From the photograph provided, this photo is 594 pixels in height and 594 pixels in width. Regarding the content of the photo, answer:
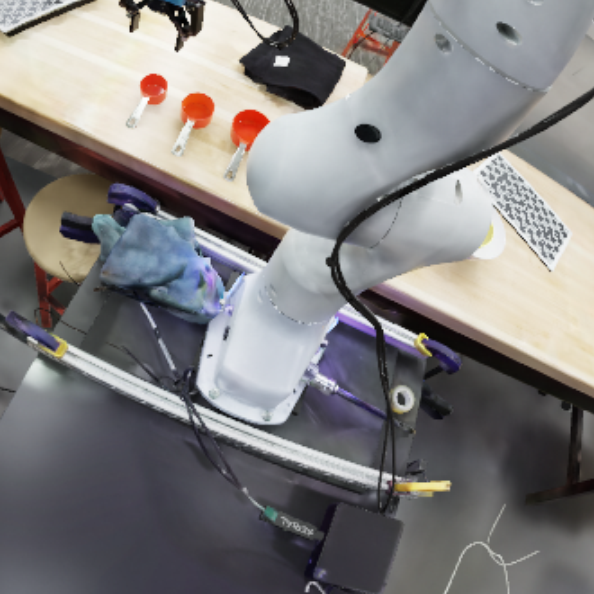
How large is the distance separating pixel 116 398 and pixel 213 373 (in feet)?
0.462

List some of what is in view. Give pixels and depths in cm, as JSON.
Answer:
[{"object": "blue-grey cloth", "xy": [170, 251], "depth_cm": 65.1}, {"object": "checkered board", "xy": [13, 18], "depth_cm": 72.9}]

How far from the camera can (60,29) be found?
2.635 feet

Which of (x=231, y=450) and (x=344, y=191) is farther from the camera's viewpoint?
(x=231, y=450)

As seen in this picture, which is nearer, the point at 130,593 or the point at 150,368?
the point at 130,593

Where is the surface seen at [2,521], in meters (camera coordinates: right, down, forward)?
(-0.357, 0.312, 0.482)

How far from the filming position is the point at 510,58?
0.244 meters

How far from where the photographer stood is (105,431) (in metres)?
0.590

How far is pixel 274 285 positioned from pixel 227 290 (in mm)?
184

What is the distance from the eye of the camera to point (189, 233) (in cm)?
70.0

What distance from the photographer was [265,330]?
59.5 centimetres

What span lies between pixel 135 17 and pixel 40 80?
243 mm

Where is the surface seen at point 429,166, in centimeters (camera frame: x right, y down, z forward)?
(10.0, -9.3, 33.2)

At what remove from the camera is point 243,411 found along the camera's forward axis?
63.8 centimetres

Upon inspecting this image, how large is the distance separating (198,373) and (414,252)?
1.144 ft

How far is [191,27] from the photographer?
63.8cm

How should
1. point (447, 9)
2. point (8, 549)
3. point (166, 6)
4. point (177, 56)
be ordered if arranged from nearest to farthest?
point (447, 9)
point (8, 549)
point (166, 6)
point (177, 56)

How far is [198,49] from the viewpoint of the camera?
916 millimetres
